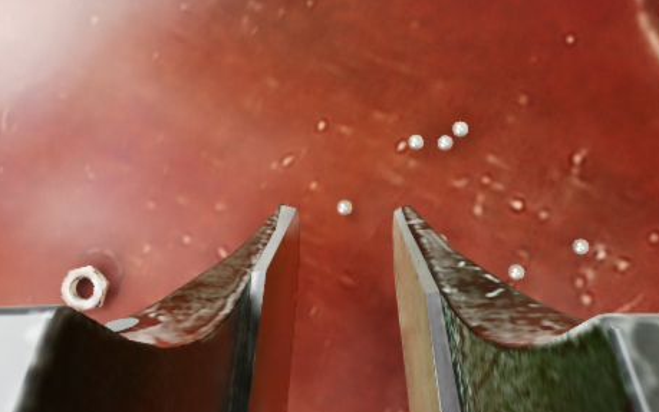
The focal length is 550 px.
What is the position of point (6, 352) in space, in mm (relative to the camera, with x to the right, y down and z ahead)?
(-19, 9, 32)

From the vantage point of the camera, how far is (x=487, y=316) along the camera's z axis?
0.244 feet

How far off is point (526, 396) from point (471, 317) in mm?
25

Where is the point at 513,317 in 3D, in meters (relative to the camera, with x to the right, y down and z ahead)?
(0.025, 0.015, 0.073)

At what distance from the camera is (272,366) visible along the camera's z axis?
0.341 feet

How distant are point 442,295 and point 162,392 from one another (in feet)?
0.15

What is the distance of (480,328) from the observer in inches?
2.71

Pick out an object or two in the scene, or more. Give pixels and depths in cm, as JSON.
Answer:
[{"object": "hex nut", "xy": [98, 302], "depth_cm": 17.1}]

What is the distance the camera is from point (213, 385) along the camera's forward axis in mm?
71

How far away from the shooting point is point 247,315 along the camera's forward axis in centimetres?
9.2

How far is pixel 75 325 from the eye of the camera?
3.6cm

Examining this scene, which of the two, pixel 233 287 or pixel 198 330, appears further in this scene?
pixel 233 287

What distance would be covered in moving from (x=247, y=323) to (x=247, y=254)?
1.9cm

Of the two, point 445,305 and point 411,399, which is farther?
point 411,399

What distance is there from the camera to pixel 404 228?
120mm

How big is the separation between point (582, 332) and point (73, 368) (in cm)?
3.3

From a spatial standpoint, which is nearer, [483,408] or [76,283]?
[483,408]

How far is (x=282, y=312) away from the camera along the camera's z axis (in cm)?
11.7
